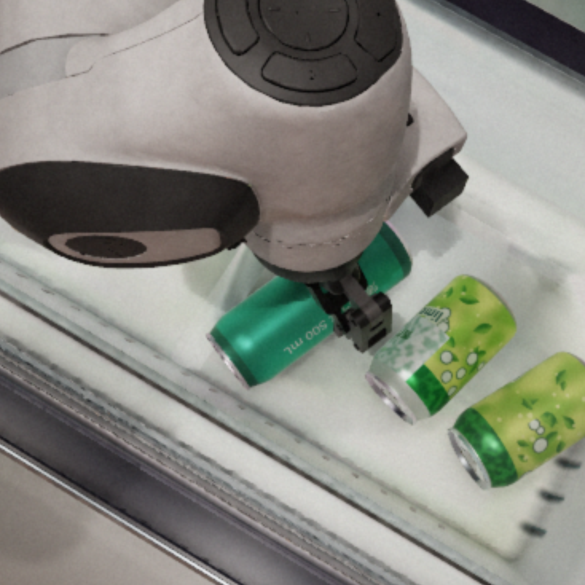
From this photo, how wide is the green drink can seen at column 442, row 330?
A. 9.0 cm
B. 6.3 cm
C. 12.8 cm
B

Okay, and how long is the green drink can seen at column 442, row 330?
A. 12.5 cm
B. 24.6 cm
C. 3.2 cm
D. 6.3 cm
A

